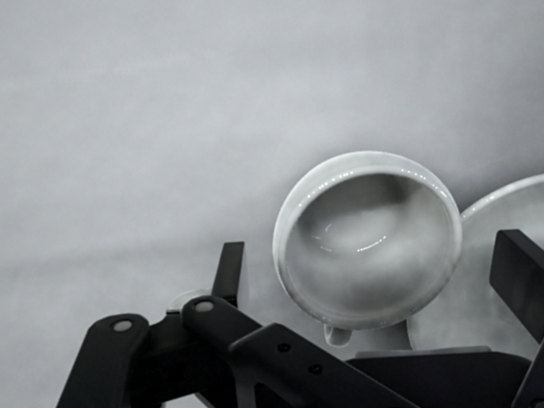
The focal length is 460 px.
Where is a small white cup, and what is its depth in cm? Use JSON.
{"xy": [404, 247], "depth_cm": 18.9}
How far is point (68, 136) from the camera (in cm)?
18.4
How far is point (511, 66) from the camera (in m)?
0.182
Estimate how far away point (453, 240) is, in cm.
15.7
